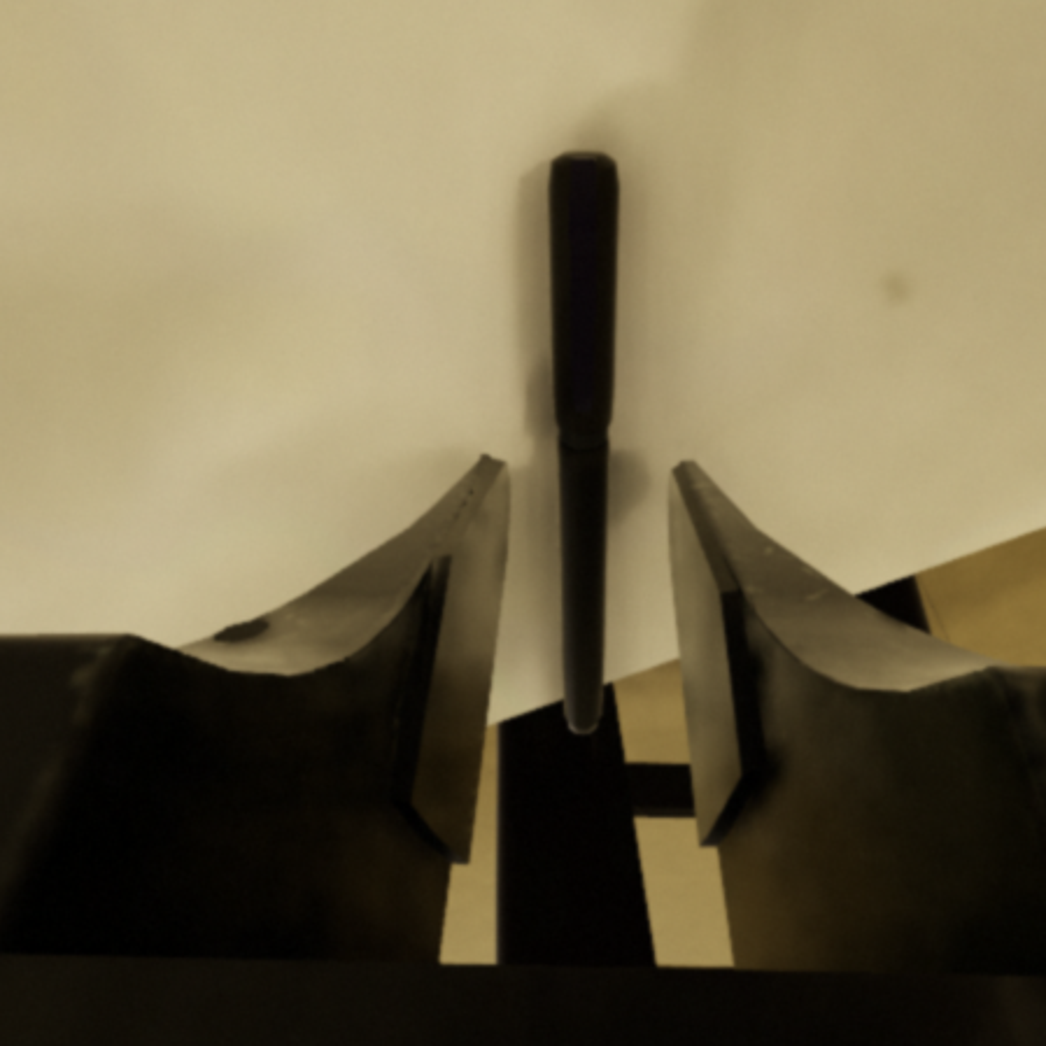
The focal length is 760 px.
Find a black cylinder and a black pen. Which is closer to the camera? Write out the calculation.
Black cylinder: at (574, 390), depth ≈ 13.2 cm
Black pen: at (578, 637), depth ≈ 17.4 cm
Compare the depths: 13.2 < 17.4
Answer: black cylinder
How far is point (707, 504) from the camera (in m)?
0.117
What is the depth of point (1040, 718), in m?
0.032
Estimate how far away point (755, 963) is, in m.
0.091
